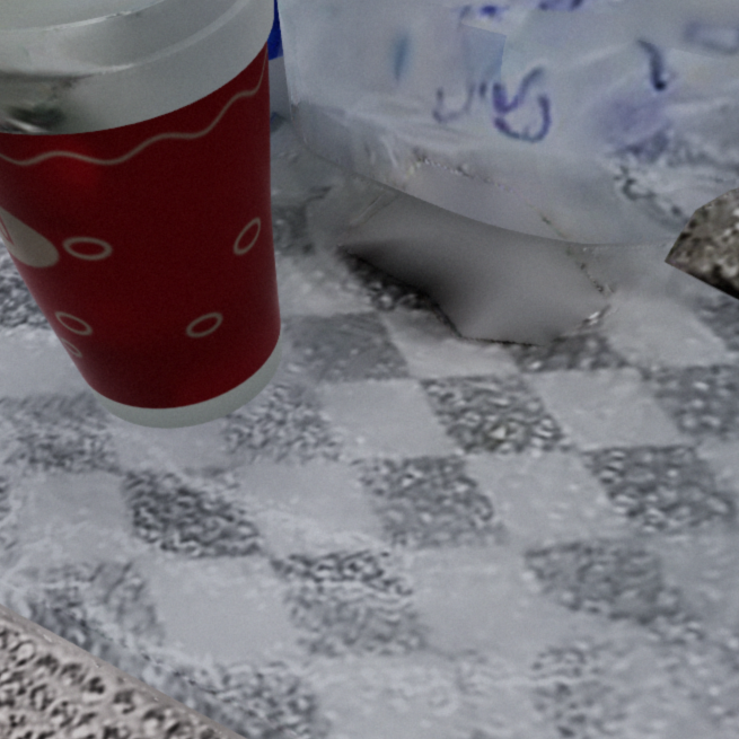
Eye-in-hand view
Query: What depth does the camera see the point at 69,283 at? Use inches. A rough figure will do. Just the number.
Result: 10
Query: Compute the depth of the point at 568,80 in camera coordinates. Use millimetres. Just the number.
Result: 313
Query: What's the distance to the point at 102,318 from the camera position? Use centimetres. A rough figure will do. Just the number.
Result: 25
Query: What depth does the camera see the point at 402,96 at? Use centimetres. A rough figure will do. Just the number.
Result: 34
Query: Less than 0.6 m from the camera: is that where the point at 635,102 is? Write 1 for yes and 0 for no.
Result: 1
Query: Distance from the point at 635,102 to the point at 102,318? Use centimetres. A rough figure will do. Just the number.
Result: 18
